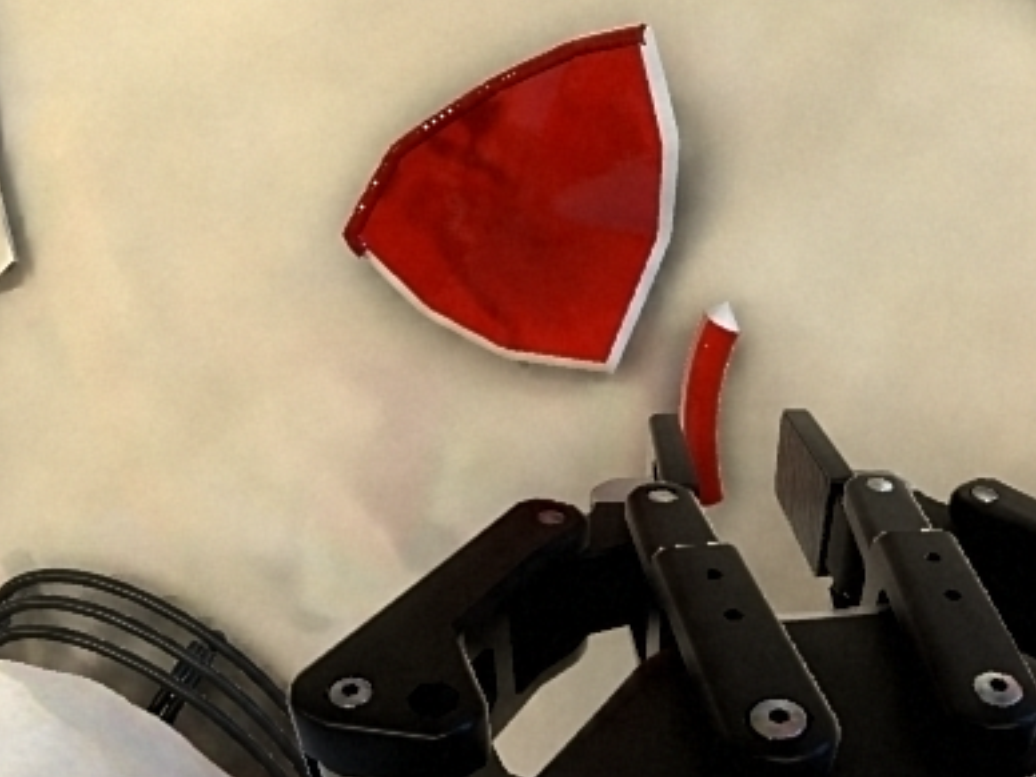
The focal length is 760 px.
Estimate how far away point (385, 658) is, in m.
0.084
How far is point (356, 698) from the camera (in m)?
0.076
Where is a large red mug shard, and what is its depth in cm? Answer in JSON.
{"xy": [497, 204], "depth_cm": 18.4}
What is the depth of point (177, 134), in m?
0.182
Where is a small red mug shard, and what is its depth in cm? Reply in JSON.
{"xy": [706, 351], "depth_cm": 18.7}
